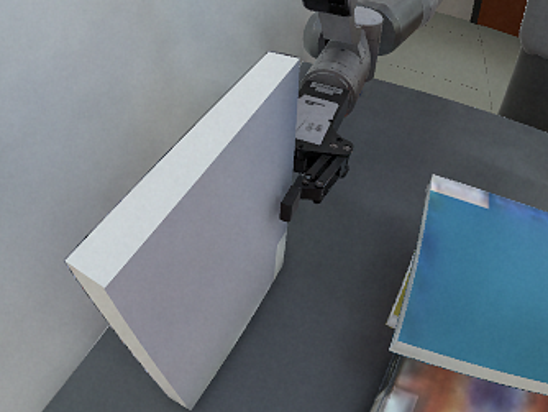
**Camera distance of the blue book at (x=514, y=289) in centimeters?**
~25.8 centimeters

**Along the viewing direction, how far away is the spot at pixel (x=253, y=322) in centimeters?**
~34.8 centimeters

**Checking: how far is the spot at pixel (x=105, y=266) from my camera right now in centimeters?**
~12.3 centimeters

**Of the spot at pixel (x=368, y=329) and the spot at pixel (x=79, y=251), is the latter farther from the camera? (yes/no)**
no

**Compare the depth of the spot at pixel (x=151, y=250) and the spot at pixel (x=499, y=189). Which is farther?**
the spot at pixel (x=499, y=189)

